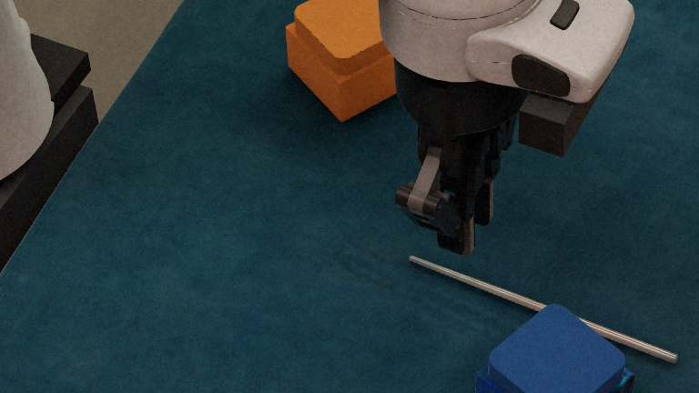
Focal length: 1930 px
Tell me if the thin stick at (501, 292) is beyond 2 feet from the camera.
(a) Yes (b) No
(a) Yes

Tell me the distance from the camera to the spot at pixel (627, 258).
(a) 16.7 feet (b) 1.9 feet (c) 4.0 feet (d) 8.1 feet
(c) 4.0 feet

What is the distance between the camera and the spot at pixel (400, 92)?
(a) 1.2 feet (b) 3.4 feet (c) 2.4 feet (d) 1.7 feet
(b) 3.4 feet

Estimate how far from the lens the spot at pixel (240, 253) is.
(a) 1.8 feet (b) 4.0 feet
(b) 4.0 feet

Tell me the distance from the viewpoint to the spot at pixel (411, 241).
(a) 4.0 feet (b) 20.3 feet (c) 6.9 feet (d) 11.8 feet
(a) 4.0 feet

The spot at pixel (178, 109) closer than 9.8 feet to the lens?
(a) Yes (b) No
(a) Yes

How far does the camera sit from the spot at pixel (601, 197)?
(a) 4.1 feet (b) 2.6 feet
(a) 4.1 feet

Please estimate how far the spot at pixel (411, 241) lies from the thin stick at (501, 292).
(a) 0.5 feet (b) 0.2 feet (c) 0.7 feet (d) 0.3 feet
(b) 0.2 feet

